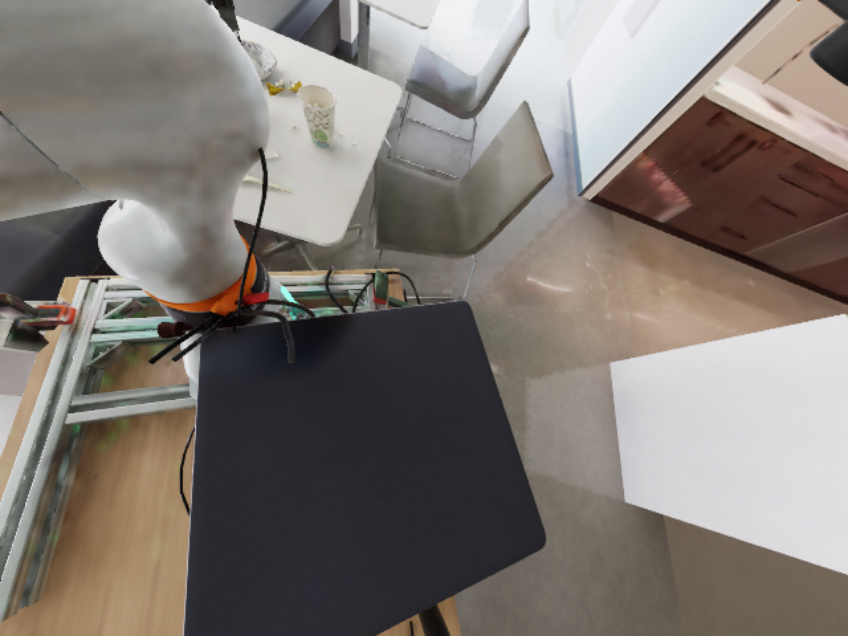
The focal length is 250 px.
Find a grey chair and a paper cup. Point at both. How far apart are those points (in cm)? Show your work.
Grey chair: pixel (489, 196), depth ~ 104.6 cm
Paper cup: pixel (321, 117), depth ~ 61.7 cm
Gap across the image ~ 53.6 cm
Depth gap = 104.6 - 61.7 = 42.9 cm
Total distance = sqrt(gap across the image**2 + depth gap**2) = sqrt(53.6**2 + 42.9**2) = 68.7 cm
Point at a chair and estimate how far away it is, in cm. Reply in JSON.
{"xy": [475, 92], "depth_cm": 159.8}
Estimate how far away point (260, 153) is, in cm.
19.8
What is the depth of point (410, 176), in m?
1.169
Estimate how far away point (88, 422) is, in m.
0.355
